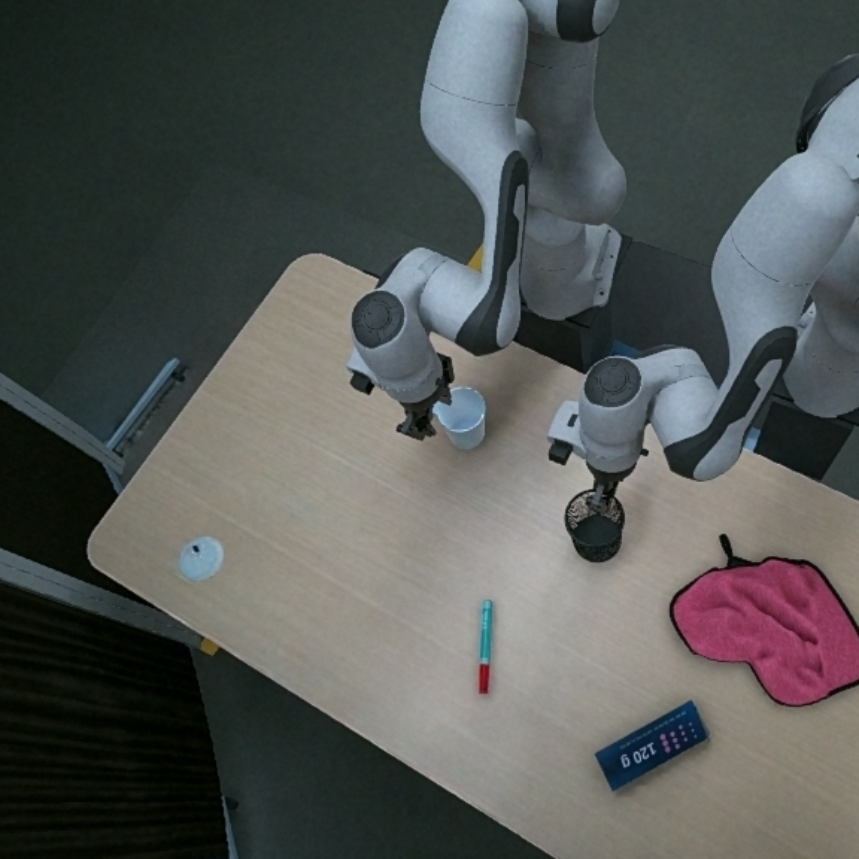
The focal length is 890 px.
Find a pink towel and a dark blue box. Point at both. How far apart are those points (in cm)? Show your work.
Pink towel: at (744, 606), depth ~ 137.7 cm
Dark blue box: at (649, 755), depth ~ 129.5 cm
Difference in the image plane ~ 25.5 cm
Depth difference = 137.7 - 129.5 = 8.2 cm
Straight-line distance = sqrt(difference in the image plane**2 + depth difference**2) = sqrt(25.5**2 + 8.2**2) = 26.8 cm
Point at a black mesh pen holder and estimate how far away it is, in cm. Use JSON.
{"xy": [586, 537], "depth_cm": 145.9}
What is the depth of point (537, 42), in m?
1.129
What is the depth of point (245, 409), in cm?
161.0
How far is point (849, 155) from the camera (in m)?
0.891
